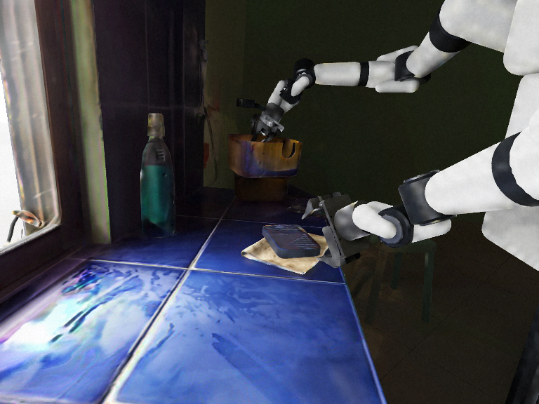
The longest measurement of the teal bottle @ x=160, y=204 is around 22.6 cm.
The stool lies at roughly 163.1 cm from the camera.
The width across the teal bottle @ x=160, y=204 works out to 7.3 cm.
The stool @ x=420, y=246 lies at a distance from the yellow basket @ x=276, y=164 of about 114.4 cm.
